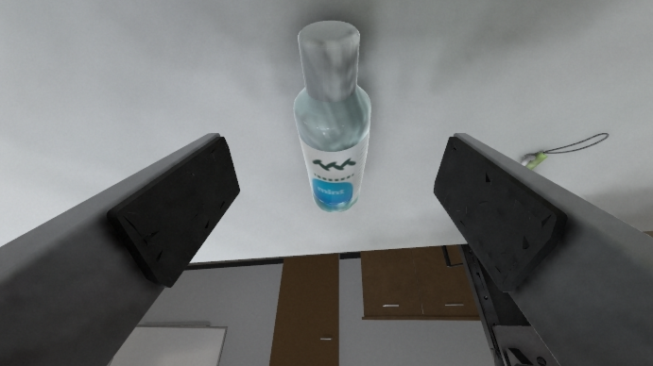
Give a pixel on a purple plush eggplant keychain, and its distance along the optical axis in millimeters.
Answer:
(528, 162), 163 millimeters

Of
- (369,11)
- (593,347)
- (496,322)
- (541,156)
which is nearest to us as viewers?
(593,347)

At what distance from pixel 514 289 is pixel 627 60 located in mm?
154

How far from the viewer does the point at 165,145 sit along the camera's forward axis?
0.171m

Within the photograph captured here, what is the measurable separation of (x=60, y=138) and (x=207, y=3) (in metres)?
0.172

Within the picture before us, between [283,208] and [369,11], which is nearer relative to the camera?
[369,11]

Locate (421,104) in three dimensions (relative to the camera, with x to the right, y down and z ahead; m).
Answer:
(0.061, -0.050, 0.130)

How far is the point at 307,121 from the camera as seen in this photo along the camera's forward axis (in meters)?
0.101

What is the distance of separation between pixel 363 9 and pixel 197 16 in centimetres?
7.4

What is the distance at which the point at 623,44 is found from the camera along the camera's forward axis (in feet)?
0.319

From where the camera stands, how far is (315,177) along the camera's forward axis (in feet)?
0.454

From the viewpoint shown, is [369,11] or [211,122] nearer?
[369,11]

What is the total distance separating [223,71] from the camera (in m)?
0.119

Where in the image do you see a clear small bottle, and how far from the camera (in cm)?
[336,137], 10.2 cm

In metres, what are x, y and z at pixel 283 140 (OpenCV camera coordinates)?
(-0.032, -0.032, 0.161)

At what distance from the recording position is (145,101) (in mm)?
138

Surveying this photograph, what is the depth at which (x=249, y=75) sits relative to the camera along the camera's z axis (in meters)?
0.121

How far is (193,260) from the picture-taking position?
488 mm

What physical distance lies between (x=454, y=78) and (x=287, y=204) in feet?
0.637
